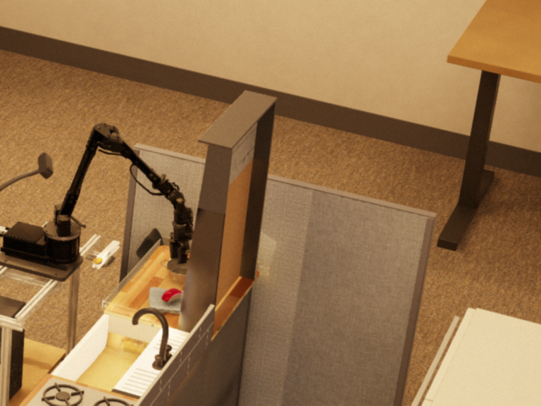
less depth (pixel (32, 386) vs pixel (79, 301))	Pixel (32, 386)
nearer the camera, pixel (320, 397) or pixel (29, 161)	Pixel (320, 397)
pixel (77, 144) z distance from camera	637 cm
